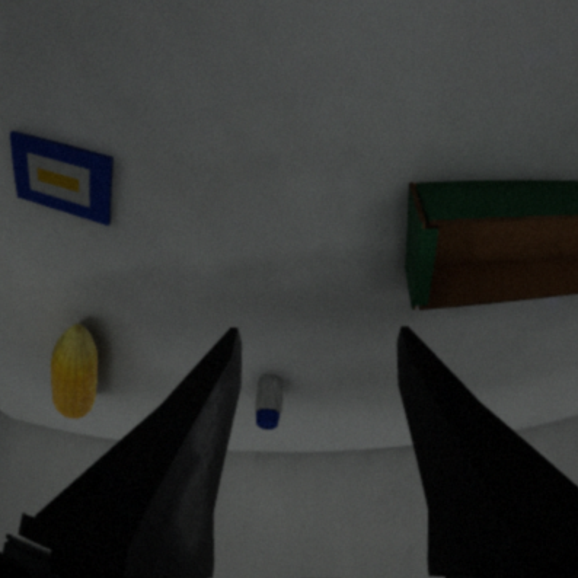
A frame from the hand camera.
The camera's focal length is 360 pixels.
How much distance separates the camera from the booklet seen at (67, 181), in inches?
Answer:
Roughly 6.6 in.
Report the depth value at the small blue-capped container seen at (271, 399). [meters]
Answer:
Roughly 0.292 m.
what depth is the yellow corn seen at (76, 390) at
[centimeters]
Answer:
Around 28.3 cm.
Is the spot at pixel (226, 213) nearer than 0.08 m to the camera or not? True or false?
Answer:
False
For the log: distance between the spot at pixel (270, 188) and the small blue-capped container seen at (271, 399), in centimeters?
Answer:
The distance is about 18.6 cm.
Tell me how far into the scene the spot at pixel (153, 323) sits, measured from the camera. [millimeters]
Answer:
267 mm, roughly.
